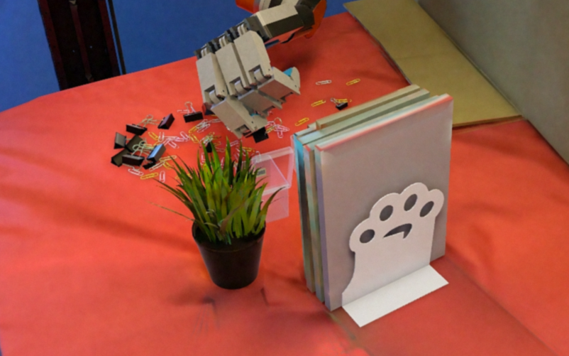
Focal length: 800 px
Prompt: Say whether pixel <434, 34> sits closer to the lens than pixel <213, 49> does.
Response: no

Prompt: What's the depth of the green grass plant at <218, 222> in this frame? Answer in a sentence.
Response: The green grass plant at <218, 222> sits about 916 mm away.

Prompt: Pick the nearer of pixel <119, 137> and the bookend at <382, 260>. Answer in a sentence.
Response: That would be the bookend at <382, 260>.

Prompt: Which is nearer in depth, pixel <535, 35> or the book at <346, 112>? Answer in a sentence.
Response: The book at <346, 112> is nearer the lens.

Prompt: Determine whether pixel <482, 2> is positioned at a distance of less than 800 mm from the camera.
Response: no

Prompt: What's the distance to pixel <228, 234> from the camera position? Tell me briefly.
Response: Somewhere near 962 mm.

